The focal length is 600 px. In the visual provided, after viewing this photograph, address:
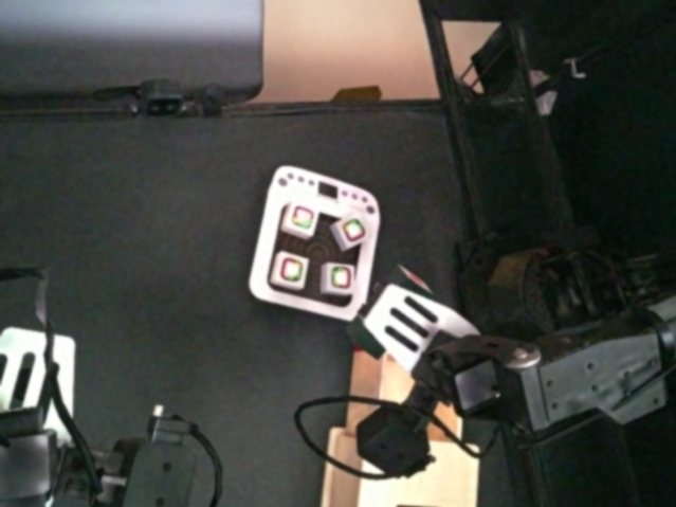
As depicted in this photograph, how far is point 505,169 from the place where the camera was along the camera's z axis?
946 millimetres

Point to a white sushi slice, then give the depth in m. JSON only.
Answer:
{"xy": [357, 232], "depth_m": 0.762}

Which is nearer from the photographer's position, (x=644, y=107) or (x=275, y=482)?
(x=275, y=482)

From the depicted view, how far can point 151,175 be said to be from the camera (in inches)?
28.85

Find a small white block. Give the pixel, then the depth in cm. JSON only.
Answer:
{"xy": [299, 217], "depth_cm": 73.7}

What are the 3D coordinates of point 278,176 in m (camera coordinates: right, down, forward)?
(-0.075, -0.098, 0.763)

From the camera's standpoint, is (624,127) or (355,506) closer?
(355,506)

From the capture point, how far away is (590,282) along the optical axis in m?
0.761

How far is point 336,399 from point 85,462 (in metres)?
0.209

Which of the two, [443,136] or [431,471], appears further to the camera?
[443,136]

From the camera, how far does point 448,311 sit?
0.515 meters

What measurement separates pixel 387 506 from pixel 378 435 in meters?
0.222

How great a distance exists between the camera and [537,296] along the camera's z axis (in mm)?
798

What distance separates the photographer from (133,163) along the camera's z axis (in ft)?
2.385

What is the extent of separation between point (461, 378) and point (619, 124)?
596mm

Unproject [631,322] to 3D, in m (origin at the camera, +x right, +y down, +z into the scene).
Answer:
(0.211, 0.049, 0.433)

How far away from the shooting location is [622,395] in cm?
41.2

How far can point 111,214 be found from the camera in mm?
706

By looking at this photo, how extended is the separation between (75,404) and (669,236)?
0.801 m
